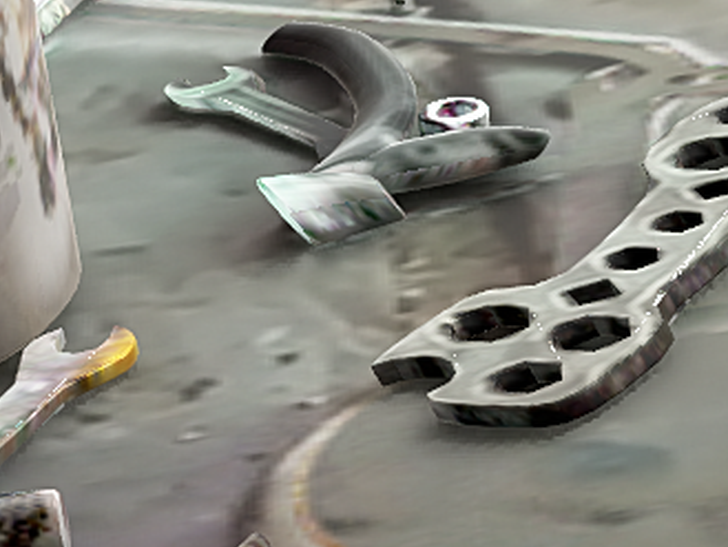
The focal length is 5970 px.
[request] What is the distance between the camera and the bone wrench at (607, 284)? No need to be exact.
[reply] Somewhere near 110 cm.
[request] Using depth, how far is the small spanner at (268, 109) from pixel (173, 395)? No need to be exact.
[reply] Around 13 cm.
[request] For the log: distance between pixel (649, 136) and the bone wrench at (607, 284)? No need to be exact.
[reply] Roughly 8 cm.
